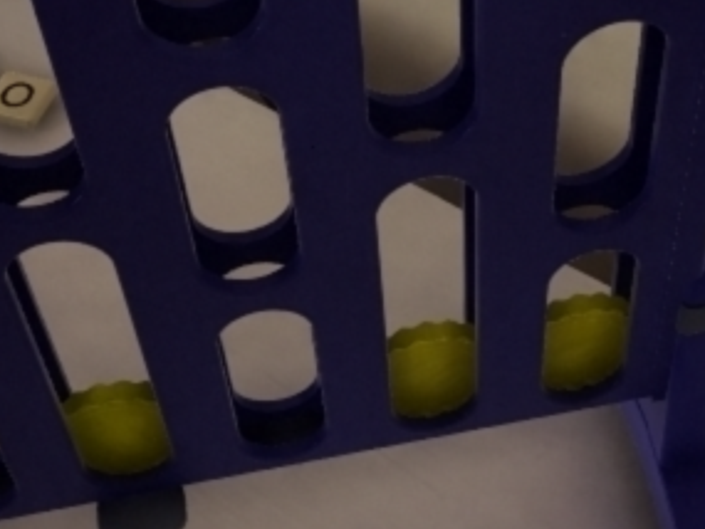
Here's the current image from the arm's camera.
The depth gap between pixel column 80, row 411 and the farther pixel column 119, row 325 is 11.2 cm.
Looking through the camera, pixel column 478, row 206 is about 27.4 cm away.
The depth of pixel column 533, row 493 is 38.2 cm.
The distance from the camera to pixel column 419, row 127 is 27.1 cm.
